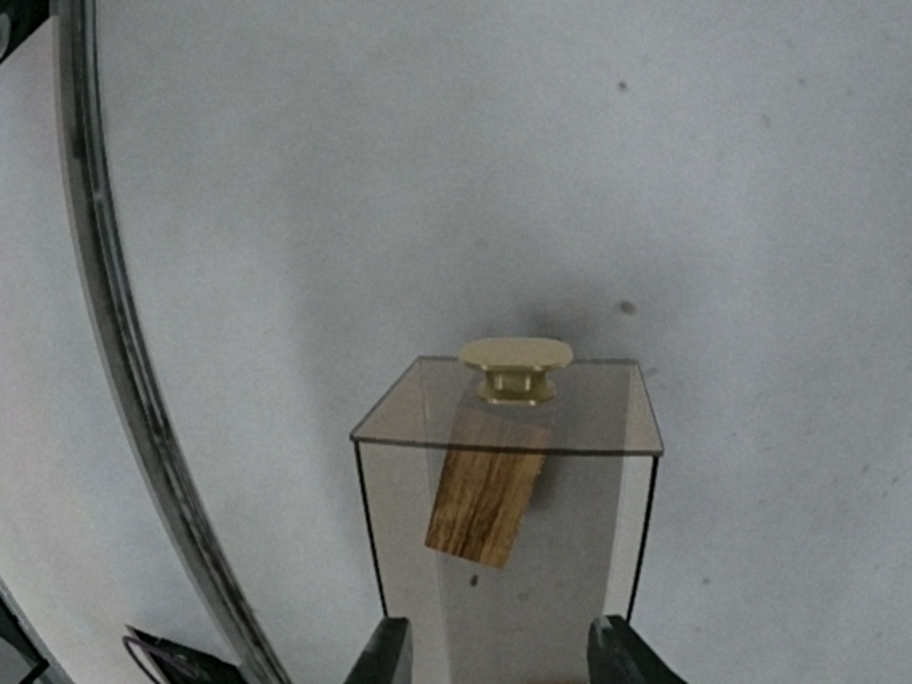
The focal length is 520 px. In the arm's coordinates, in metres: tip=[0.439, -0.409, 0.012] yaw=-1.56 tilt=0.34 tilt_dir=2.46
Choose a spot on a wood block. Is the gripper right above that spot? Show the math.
Wood block: at (496, 495)
Spot straight below the gripper: (537, 467)
Gap right in the picture ≈ -0.010 m
Gap up in the picture ≈ 0.006 m (measured in the arm's xy plane; from this camera angle, the point appears below the landing spot)
Picture right, in the arm's axes = (cos(yaw), sin(yaw)) = (cos(-1.56), sin(-1.56)) = (0.011, -1.000)
Picture up, in the arm's axes = (-sin(yaw), cos(yaw)) = (1.000, 0.011)
Move = gap right * picture right + gap up * picture up = -0.010 * (0.011, -1.000) + 0.006 * (1.000, 0.011) = (0.006, 0.010) m
New position = tip + move = (0.439, -0.409) + (0.006, 0.010) = (0.445, -0.399) m
Distance to move = sqrt(0.006^2 + 0.010^2) = 0.012 m
Lined up (within 0.02 m)? 0.012 < 0.02, so yes
